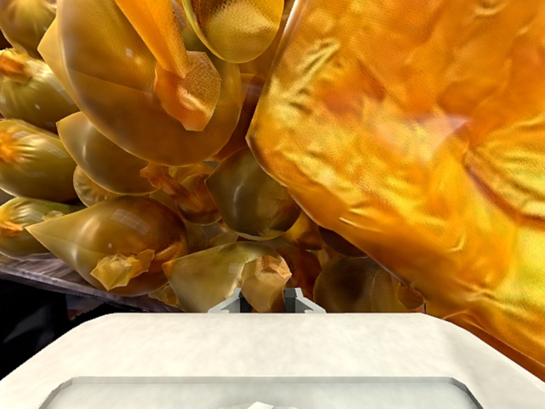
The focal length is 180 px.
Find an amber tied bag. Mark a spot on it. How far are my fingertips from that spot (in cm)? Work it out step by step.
Where the fingertips would meet: pixel (268, 295), depth ≈ 15.4 cm
Amber tied bag: pixel (180, 110), depth ≈ 10.4 cm
Forward = object depth - fingertip depth = 10.4 - 15.4 = -5.0 cm
Right of the fingertips ≈ -5.0 cm
Down from the fingertips ≈ -13.3 cm
Distance = √(forward² + right² + down²) = √((-5.0)² + (-5.0)² + (-13.3)²) = 15.1 cm
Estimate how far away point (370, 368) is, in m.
0.069
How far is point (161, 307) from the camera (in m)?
0.271
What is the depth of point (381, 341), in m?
0.082
